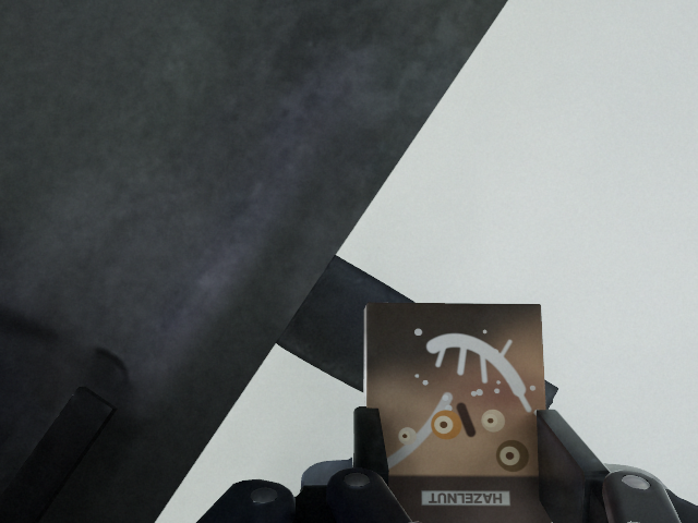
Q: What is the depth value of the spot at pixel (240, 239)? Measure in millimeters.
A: 1058 mm.
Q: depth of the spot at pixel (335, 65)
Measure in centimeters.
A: 112.6 cm.
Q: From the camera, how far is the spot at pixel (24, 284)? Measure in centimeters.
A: 103.0 cm.
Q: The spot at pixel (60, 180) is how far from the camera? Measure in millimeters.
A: 1067 mm.
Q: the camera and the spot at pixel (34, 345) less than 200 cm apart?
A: Yes.
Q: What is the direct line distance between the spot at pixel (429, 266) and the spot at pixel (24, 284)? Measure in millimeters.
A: 970 mm.
